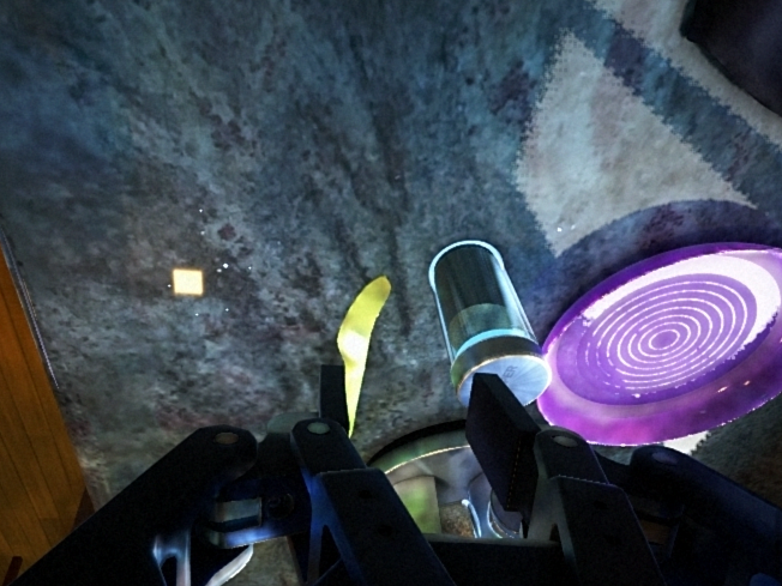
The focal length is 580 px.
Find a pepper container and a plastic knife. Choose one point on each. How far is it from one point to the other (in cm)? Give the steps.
Pepper container: at (477, 314), depth: about 27.9 cm
Plastic knife: at (372, 294), depth: about 34.8 cm
Gap in the image plane: about 4.9 cm
Depth gap = 34.8 - 27.9 = 6.9 cm
Total distance = sqrt(gap in the image plane^2 + depth gap^2) = sqrt(4.9^2 + 6.9^2) = 8.5 cm
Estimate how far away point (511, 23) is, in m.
0.250
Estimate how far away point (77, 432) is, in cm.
43.0
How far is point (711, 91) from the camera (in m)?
0.275
